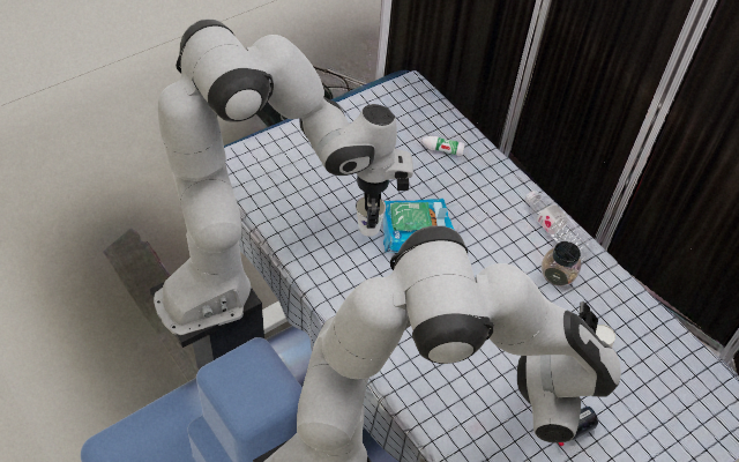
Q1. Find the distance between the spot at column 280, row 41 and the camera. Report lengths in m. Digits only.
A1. 1.61

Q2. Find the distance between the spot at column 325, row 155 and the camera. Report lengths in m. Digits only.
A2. 1.88

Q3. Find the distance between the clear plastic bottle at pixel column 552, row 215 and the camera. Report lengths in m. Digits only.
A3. 2.23

